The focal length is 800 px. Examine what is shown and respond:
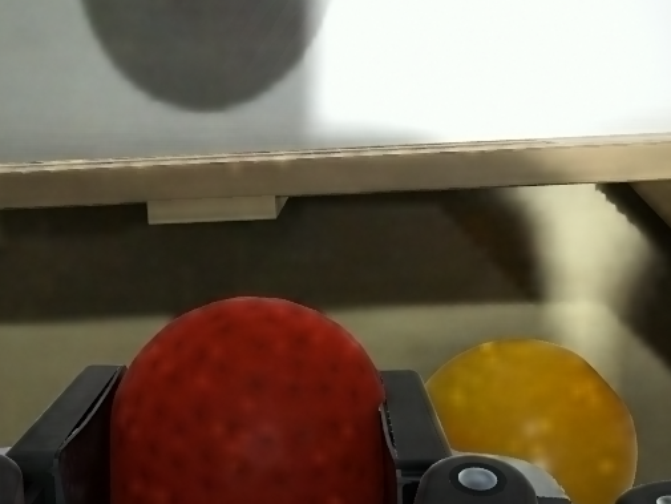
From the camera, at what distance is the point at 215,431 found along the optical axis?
0.101 meters

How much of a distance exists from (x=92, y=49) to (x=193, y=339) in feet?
0.496

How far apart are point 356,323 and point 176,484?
14.2 centimetres

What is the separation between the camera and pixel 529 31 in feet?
0.756

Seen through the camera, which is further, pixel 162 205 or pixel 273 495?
pixel 162 205

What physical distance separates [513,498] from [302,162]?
11.7cm

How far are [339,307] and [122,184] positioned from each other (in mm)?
81

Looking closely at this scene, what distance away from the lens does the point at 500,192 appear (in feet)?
0.770

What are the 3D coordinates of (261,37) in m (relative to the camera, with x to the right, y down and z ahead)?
(-0.022, -0.062, 0.231)

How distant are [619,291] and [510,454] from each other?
0.076m

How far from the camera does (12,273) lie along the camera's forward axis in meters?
0.238

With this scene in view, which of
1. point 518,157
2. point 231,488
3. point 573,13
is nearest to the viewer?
point 231,488

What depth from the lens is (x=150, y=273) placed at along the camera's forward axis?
238 millimetres

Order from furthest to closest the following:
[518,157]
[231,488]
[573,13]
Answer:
1. [573,13]
2. [518,157]
3. [231,488]

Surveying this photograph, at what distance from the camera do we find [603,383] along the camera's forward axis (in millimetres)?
202

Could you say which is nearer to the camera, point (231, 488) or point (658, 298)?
point (231, 488)

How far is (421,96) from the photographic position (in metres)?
0.234

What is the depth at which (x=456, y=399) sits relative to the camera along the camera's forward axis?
0.199 m

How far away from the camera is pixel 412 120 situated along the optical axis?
23.5 cm

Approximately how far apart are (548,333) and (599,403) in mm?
48

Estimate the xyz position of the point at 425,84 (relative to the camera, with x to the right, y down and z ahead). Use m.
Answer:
(0.026, -0.049, 0.233)

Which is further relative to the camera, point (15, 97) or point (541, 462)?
point (15, 97)

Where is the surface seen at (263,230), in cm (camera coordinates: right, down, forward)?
(-2.1, -0.6, 23.6)
